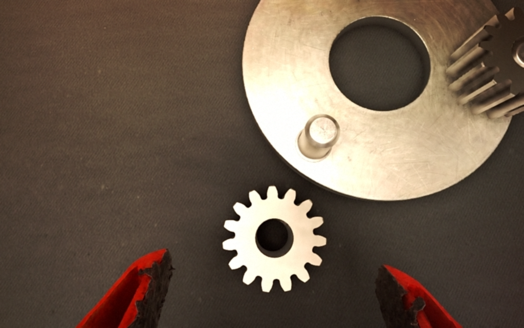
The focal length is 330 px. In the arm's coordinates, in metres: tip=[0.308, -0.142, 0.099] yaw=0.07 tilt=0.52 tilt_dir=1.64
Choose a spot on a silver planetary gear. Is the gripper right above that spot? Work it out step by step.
Silver planetary gear: at (298, 240)
Where the gripper would land: (274, 264)
Offset right in the image: about 0.010 m
Offset up in the image: about 0.010 m
Image right, in the arm's axes = (cos(yaw), sin(yaw)) = (cos(0.07), sin(0.07)) = (0.998, 0.070)
Image up, in the arm's axes = (-sin(yaw), cos(yaw)) = (-0.070, 0.998)
Move = offset right * image right + offset up * image up = 0.010 * (0.998, 0.070) + 0.010 * (-0.070, 0.998) = (0.009, 0.011) m
Target = tip + move = (0.308, -0.142) + (0.009, 0.011) = (0.317, -0.131) m
Length of the move = sqrt(0.009^2 + 0.011^2) = 0.014 m
Lined up (within 0.02 m)? 0.014 < 0.02, so yes
